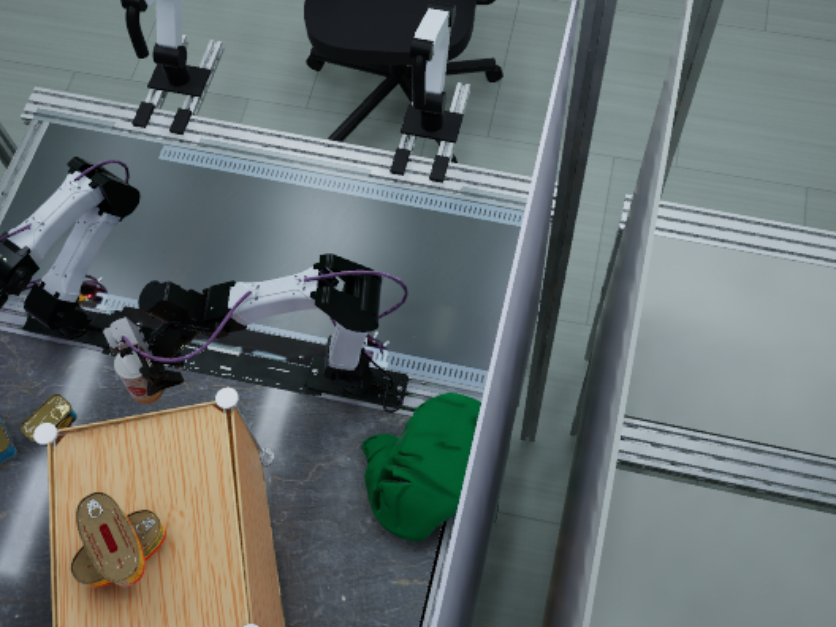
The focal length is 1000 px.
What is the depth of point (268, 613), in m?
1.686
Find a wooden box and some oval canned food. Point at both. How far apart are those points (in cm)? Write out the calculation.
Wooden box: at (236, 621), depth ≈ 153.5 cm
Oval canned food: at (92, 512), depth ≈ 153.0 cm
Offset across the image ≈ 27.6 cm
Depth offset = 153.5 - 153.0 = 0.5 cm
Total distance = √(offset across the image² + depth offset²) = √(27.6² + 0.5²) = 27.6 cm
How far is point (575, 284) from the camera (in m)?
2.974
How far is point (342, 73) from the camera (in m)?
3.310
